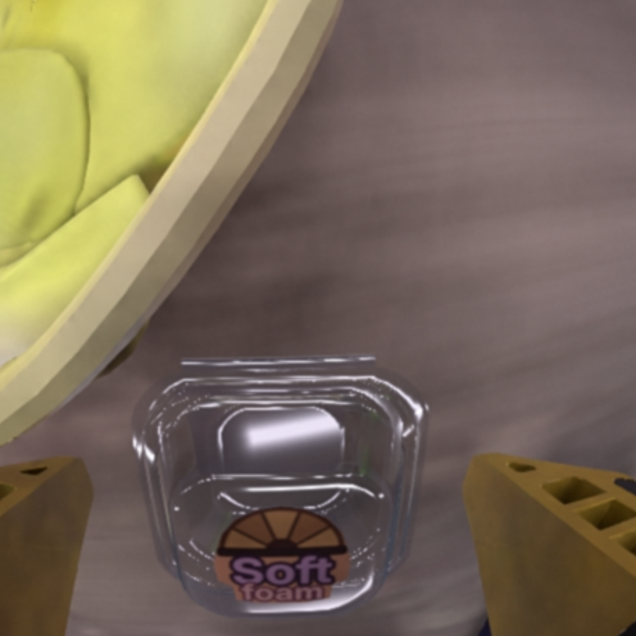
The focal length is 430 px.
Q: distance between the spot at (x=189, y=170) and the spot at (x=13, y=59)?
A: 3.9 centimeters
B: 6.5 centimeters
B

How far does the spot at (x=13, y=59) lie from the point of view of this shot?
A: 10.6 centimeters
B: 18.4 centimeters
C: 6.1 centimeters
C

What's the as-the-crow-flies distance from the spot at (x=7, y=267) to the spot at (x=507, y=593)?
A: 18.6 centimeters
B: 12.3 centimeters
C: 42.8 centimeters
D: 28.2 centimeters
B

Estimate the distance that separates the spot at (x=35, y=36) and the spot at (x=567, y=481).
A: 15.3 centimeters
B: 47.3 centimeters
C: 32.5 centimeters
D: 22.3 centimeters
A

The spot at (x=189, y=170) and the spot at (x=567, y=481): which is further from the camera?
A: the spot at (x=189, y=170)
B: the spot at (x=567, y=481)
B

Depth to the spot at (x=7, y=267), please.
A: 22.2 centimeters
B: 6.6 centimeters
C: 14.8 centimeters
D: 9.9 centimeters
B

